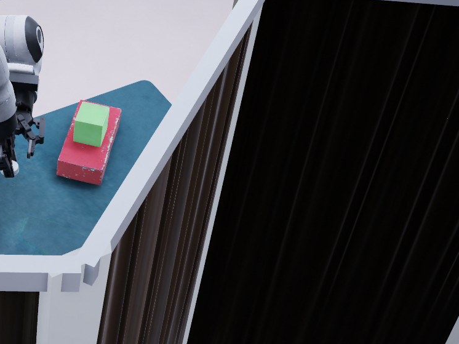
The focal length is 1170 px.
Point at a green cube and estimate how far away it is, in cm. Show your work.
Position in the image: (95, 123)
Edges: (86, 144), (95, 104)
Apparent size = sqrt((95 - 86)^2 + (144 - 104)^2) = 41 px
Real size ≈ 9.9 cm
Distance from the camera = focal length * real size / apparent size = 1170 * 9.9 / 41 = 282.5 cm
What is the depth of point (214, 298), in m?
2.224
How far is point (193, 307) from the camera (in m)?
2.244
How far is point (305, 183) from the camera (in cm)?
200.4
